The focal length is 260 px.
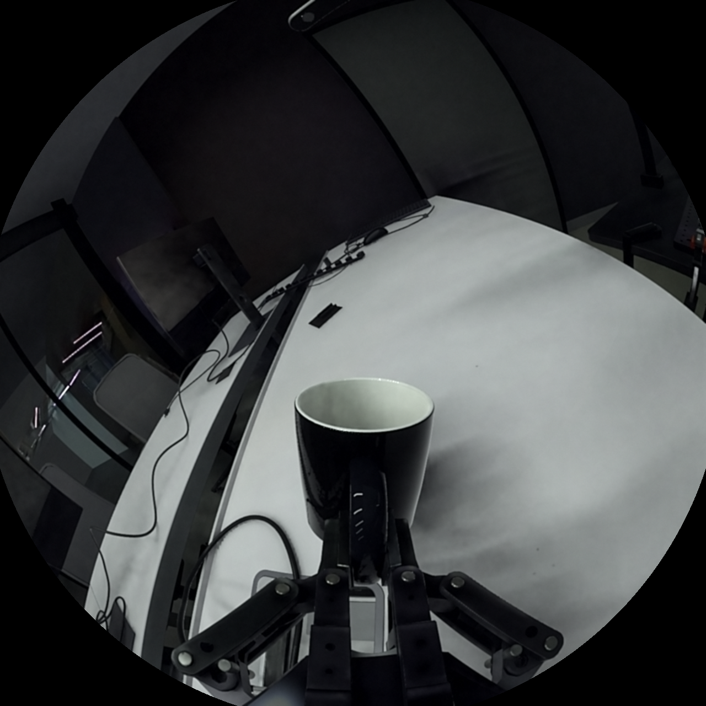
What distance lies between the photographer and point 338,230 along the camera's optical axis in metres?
1.67

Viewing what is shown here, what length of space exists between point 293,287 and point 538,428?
1.00m

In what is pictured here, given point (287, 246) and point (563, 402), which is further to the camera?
point (287, 246)

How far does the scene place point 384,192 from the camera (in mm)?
1486

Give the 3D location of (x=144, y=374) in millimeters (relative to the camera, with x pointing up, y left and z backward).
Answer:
(-138, 1324, -1243)

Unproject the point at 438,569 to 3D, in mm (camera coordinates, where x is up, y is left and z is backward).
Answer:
(-164, -64, -137)

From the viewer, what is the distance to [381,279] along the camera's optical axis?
0.60 m

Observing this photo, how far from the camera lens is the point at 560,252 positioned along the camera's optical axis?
0.31m

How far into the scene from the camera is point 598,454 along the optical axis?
123 mm

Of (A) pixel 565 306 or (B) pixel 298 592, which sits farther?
(A) pixel 565 306

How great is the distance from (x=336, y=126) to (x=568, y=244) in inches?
64.53

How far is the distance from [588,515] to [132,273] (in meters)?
0.92

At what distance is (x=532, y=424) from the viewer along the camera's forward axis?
0.18 metres

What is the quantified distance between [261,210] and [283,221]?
0.628 ft

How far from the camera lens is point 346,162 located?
136.5 cm

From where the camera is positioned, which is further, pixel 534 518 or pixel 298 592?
pixel 534 518

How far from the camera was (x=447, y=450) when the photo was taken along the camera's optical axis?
0.703ft
